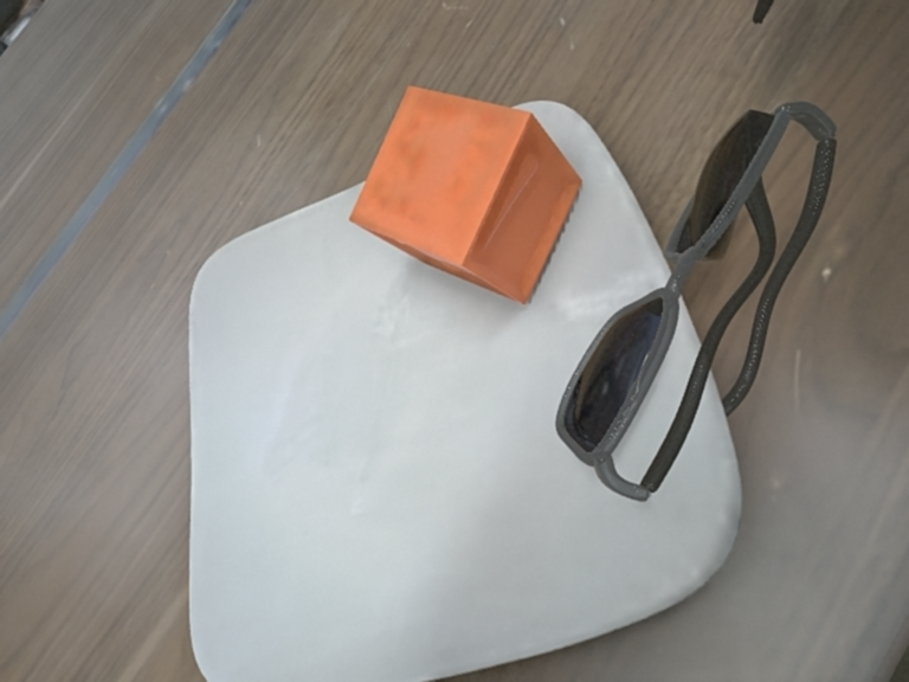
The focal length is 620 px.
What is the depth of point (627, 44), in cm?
28.4
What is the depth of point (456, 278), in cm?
26.6
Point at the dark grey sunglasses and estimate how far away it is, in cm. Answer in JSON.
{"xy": [720, 194], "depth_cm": 20.3}
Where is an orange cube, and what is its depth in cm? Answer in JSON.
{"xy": [479, 216], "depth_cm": 19.8}
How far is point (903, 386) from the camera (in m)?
0.192
